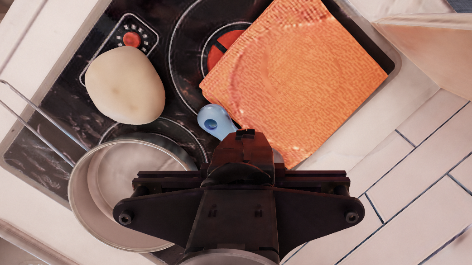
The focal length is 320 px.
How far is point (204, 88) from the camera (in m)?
0.232
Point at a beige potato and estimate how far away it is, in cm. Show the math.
Pixel: (110, 77)
Endpoints: (104, 52), (146, 123)
Size in the image = sqrt((146 - 104)^2 + (123 - 52)^2) = 82 px
True size ≈ 5.3 cm
Depth = focal length * true size / size in the image = 320 * 5.3 / 82 = 20.7 cm
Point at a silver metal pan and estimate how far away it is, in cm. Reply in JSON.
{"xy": [94, 190], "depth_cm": 26.4}
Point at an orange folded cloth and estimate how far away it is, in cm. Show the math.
Pixel: (315, 65)
Endpoints: (246, 29), (343, 122)
Size in the image = sqrt((343 - 246)^2 + (122 - 29)^2) = 134 px
True size ≈ 10.1 cm
Depth = focal length * true size / size in the image = 320 * 10.1 / 134 = 24.1 cm
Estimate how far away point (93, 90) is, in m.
0.204
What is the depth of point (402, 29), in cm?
18.5
